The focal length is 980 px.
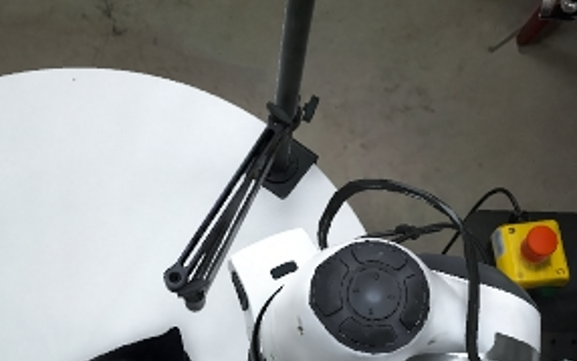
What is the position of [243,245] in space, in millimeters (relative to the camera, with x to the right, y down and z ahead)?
(-62, 89, 1348)

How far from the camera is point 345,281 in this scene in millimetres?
567

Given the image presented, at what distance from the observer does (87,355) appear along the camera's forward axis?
4.215 ft

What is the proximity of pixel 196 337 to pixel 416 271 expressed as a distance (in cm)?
77.1

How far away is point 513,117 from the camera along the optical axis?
221.1cm

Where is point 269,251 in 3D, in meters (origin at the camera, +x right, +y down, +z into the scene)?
(-0.014, 0.052, 0.718)

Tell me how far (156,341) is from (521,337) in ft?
2.426

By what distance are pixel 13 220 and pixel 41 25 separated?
994 mm

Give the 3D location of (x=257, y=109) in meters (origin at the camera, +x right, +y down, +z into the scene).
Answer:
(-0.069, -0.158, 2.186)

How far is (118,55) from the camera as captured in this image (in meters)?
2.214

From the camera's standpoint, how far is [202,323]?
1308 mm

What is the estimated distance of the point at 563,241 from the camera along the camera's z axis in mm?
1228

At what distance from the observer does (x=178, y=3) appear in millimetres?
2267

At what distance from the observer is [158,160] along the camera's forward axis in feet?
4.534

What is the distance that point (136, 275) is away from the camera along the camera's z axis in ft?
4.346
